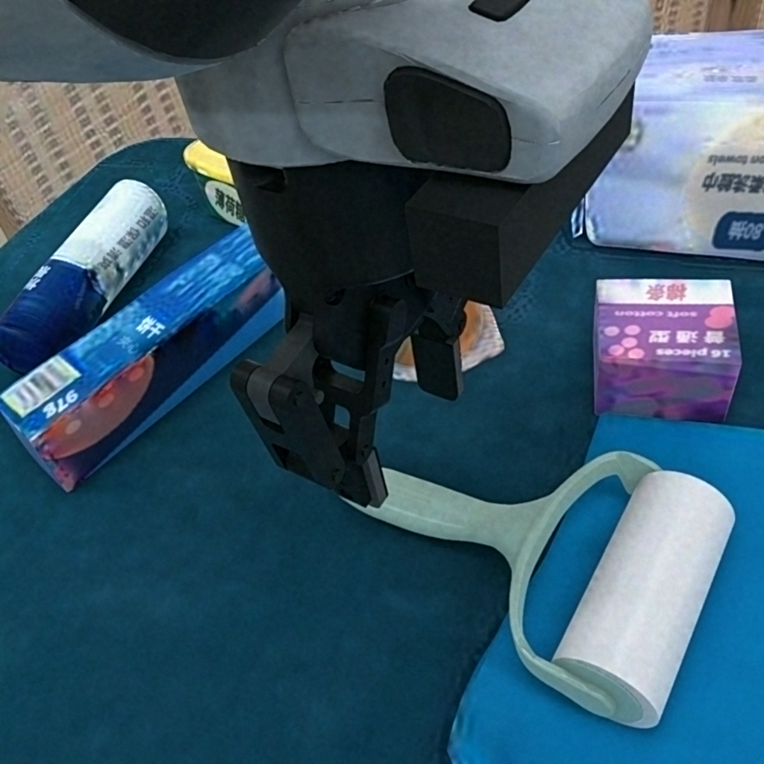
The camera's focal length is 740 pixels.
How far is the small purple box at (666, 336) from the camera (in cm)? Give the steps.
Real size ~ 7.7 cm
Endpoints: (666, 419), (667, 279)
Size in the image = sqrt((667 - 666)**2 + (419 - 279)**2) = 140 px
Depth = focal length * real size / size in the image = 740 * 7.7 / 140 = 40.7 cm
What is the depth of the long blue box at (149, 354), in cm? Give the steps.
Real size ~ 6.9 cm
Endpoints: (119, 311), (182, 400)
Size in the image = sqrt((182 - 119)**2 + (400 - 311)**2) = 109 px
Depth = focal length * real size / size in the image = 740 * 6.9 / 109 = 46.8 cm
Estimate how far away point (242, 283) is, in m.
0.471
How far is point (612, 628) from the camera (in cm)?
28.3
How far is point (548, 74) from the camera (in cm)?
16.2
